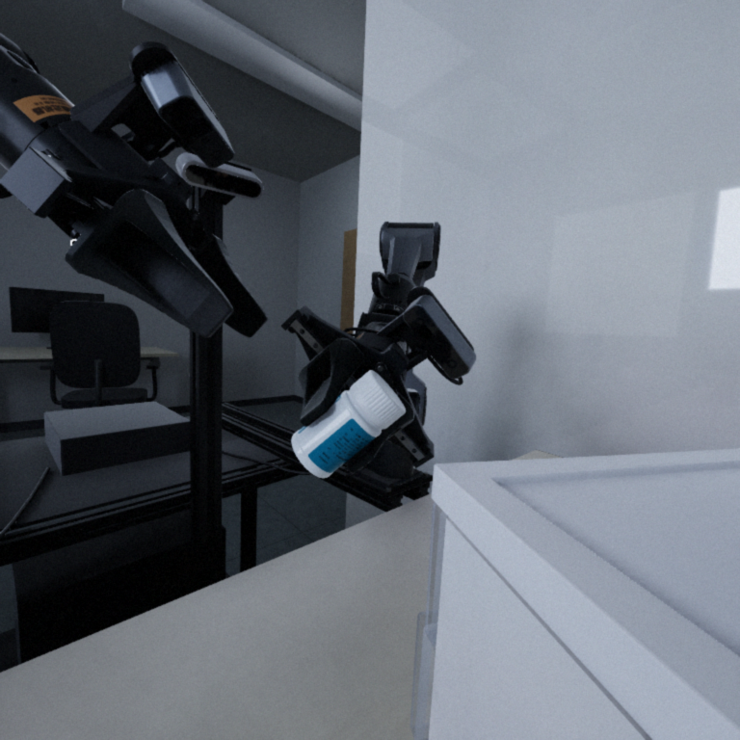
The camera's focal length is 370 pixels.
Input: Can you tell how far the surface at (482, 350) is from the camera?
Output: 1.087 m
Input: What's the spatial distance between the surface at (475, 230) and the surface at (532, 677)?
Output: 1.127 m
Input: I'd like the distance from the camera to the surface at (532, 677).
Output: 0.112 m
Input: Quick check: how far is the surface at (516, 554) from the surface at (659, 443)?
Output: 0.868 m
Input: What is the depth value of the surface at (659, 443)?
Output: 0.777 m
